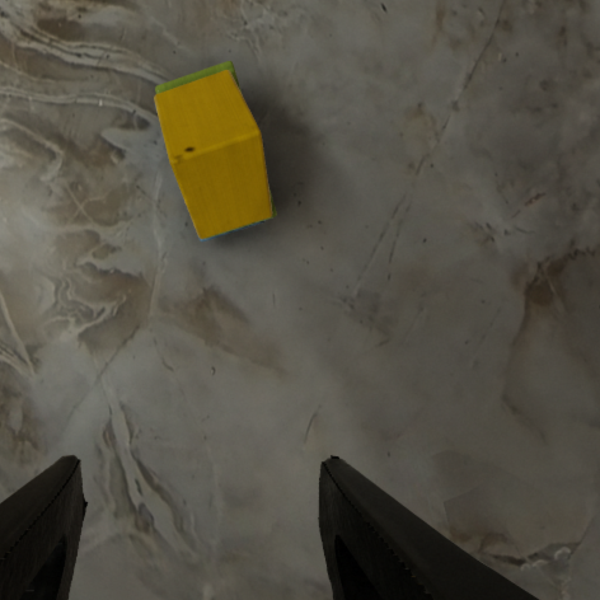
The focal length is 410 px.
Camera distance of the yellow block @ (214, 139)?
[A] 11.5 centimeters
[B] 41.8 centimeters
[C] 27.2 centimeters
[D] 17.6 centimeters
A
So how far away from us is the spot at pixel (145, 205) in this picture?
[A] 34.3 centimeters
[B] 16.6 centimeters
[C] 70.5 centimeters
B
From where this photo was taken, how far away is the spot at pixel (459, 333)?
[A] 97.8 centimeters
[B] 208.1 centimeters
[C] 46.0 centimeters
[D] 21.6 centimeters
D
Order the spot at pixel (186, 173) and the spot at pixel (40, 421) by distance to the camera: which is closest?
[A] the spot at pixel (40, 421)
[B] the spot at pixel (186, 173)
B
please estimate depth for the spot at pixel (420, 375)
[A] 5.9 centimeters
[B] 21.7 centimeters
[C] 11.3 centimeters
B
